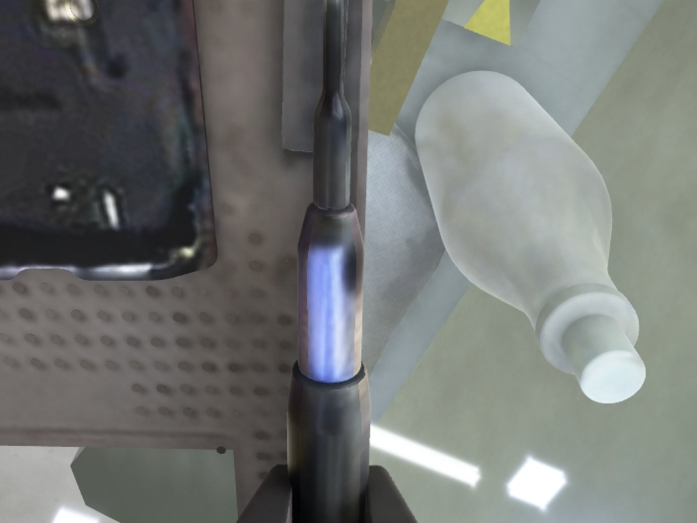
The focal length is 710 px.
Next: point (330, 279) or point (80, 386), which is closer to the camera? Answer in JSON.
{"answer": "point (330, 279)"}
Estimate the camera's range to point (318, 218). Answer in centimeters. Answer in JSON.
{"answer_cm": 7.9}
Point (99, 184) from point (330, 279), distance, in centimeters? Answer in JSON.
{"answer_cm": 3.8}
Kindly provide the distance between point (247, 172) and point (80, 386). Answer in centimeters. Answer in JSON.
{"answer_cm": 4.7}
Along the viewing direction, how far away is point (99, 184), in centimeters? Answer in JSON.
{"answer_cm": 9.7}
